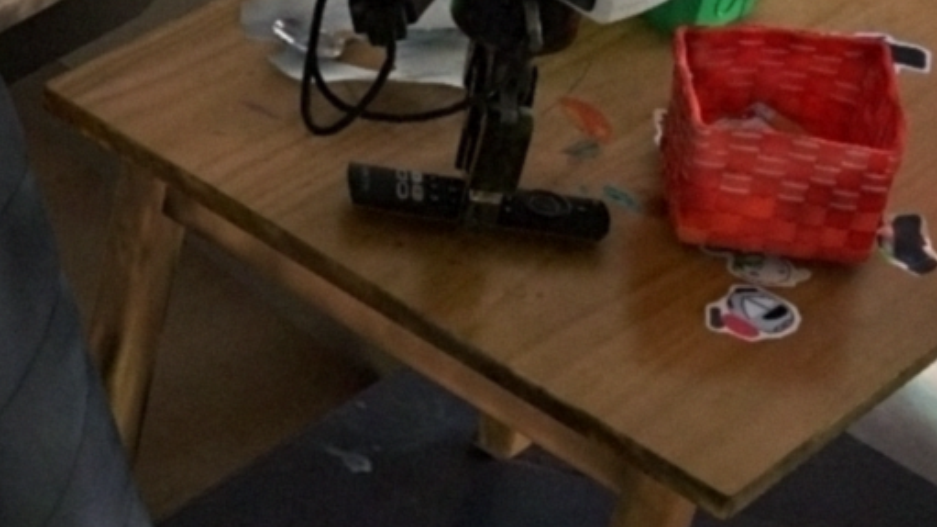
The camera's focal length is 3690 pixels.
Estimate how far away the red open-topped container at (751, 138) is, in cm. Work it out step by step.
Real span ≈ 15.1 cm
Opposite edges: (662, 129), (903, 154)
Span in the image = √((903 − 662)² + (154 − 129)²) = 242 px
Distance = focal length × real span ÷ span in the image = 3690 × 15.1 ÷ 242 = 230.2 cm
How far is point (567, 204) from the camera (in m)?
2.16
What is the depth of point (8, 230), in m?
1.71
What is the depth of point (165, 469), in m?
3.41
